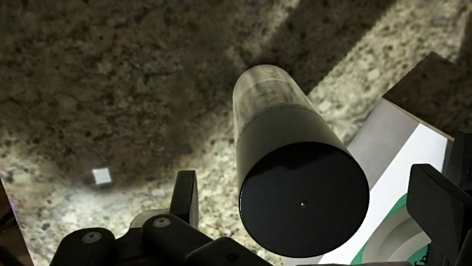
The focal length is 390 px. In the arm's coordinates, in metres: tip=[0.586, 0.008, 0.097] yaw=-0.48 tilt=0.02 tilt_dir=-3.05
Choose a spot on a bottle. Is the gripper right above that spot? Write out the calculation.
Bottle: pixel (255, 90)
Where the gripper would land: (293, 164)
Offset right in the image ~ -0.013 m
Offset up in the image ~ 0.020 m
Image right, in the arm's axes = (cos(yaw), sin(yaw)) = (cos(-0.48), sin(-0.48)) = (0.887, -0.462)
Image up, in the arm's axes = (-sin(yaw), cos(yaw)) = (0.462, 0.887)
Move = offset right * image right + offset up * image up = -0.013 * (0.887, -0.462) + 0.020 * (0.462, 0.887) = (-0.002, 0.024) m
Goal = tip + move = (0.586, 0.008) + (-0.002, 0.024) = (0.584, 0.032) m
Distance to move = sqrt((-0.002)**2 + 0.024**2) = 0.024 m
Lined up (within 0.02 m)? 0.024 >= 0.02, so no
